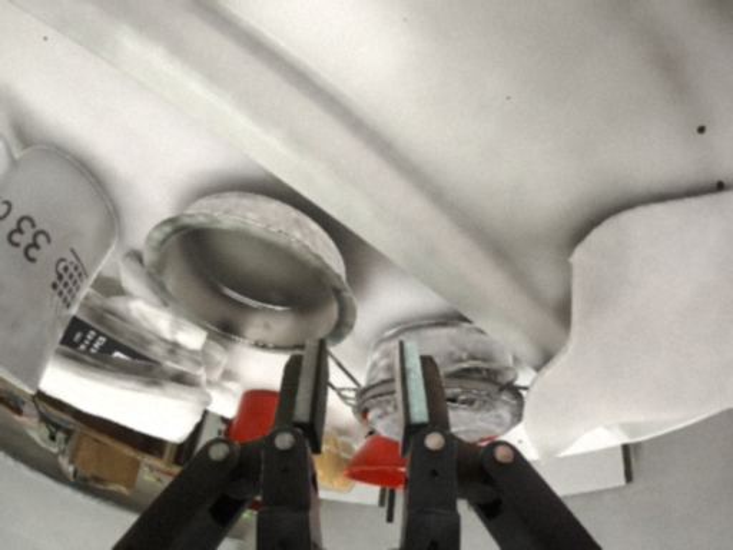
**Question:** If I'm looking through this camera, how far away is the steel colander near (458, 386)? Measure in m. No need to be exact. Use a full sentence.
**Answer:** The steel colander near (458, 386) appears at a camera distance of 0.16 meters.

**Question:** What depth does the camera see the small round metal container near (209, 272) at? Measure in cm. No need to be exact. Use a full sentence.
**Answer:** The camera sees the small round metal container near (209, 272) at a depth of 18 centimeters.

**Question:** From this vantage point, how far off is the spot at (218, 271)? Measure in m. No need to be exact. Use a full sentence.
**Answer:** The depth of the spot at (218, 271) is 0.18 meters.

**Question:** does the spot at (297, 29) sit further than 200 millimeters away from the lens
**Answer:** no

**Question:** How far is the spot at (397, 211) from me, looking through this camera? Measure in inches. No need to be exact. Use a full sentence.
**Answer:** The camera is separated from the spot at (397, 211) by 4 inches.

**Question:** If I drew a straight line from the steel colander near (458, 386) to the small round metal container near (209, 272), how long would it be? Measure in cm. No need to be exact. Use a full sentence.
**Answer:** In the real scene, the steel colander near (458, 386) and the small round metal container near (209, 272) are separated by 14 centimeters, point to point.

